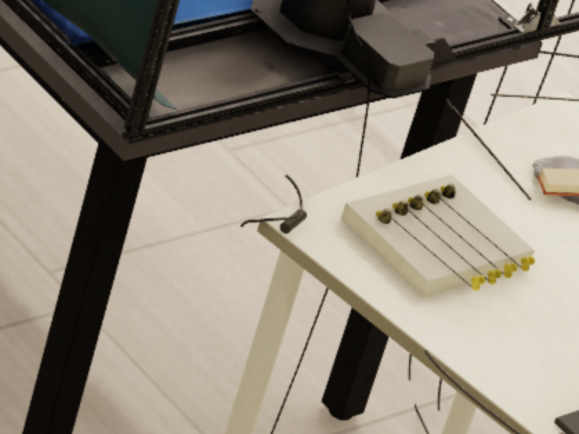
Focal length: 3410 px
3D distance between the box located at <430, 230> and the surface at <348, 13> - 1.3 feet
the surface at <248, 65> z distance from camera - 15.4 feet
the small rectangular block located at <550, 183> distance from viewpoint - 15.1 feet
camera-to-surface at <194, 89> distance - 15.1 feet
